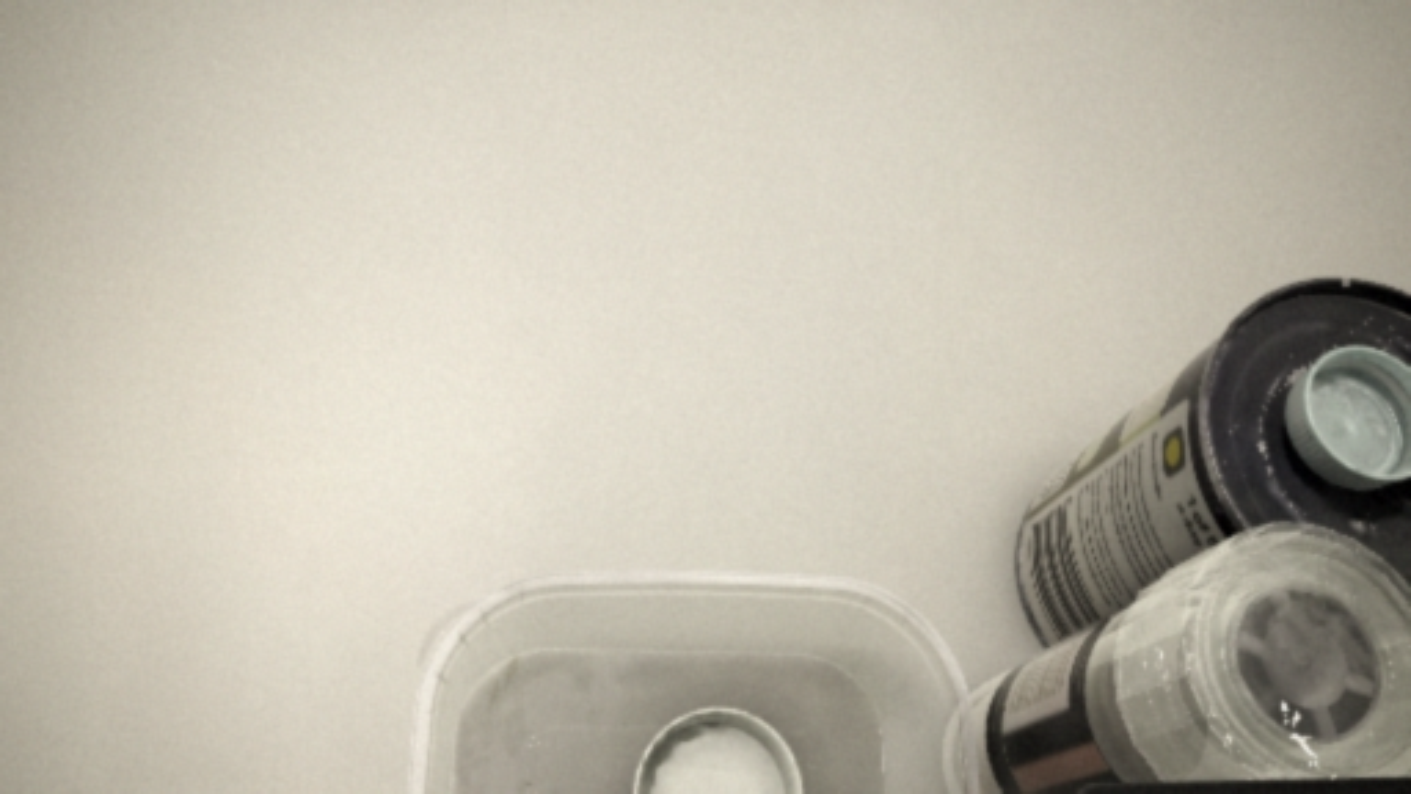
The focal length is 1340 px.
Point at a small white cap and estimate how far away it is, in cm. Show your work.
Position in the image: (1326, 403)
Opposite edges: (1347, 347), (1347, 487)
Span in the image = 487 - 347 = 140 px
Actual span ≈ 2.8 cm
Depth = focal length * actual span / span in the image = 1340 * 2.8 / 140 = 26.8 cm
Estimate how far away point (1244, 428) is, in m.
0.27
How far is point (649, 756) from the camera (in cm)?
31.4
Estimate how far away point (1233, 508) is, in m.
0.26
